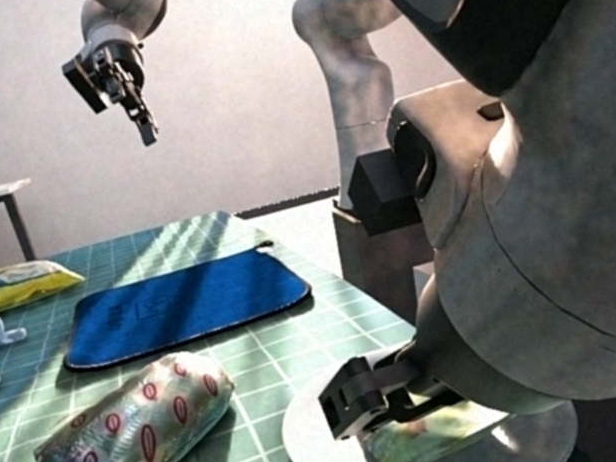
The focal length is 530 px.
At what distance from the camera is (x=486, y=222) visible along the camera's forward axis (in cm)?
15.8

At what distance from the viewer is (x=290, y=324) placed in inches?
21.75

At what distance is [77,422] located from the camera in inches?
13.94

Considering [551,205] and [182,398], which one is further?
[182,398]

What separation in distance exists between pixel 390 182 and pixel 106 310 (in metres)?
0.582

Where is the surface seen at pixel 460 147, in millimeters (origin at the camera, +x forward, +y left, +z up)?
(189, -51, 27)

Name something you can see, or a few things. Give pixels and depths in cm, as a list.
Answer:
- silver packet (115, 425): 34.0 cm
- yellow bag (32, 279): 81.0 cm
- blue towel (227, 290): 68.7 cm

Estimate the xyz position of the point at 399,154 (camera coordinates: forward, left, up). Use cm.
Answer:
(22.0, -3.6, 2.9)

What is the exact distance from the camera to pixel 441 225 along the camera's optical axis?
188mm

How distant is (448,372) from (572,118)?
125 mm

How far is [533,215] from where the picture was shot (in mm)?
142

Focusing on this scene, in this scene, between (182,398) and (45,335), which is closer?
(182,398)

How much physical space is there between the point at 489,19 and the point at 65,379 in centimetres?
53.3

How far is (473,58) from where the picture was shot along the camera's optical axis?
0.461ft

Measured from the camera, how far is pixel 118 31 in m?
0.893

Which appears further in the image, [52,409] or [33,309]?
[33,309]

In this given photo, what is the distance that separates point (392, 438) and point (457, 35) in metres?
0.249

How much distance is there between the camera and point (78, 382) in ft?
1.680
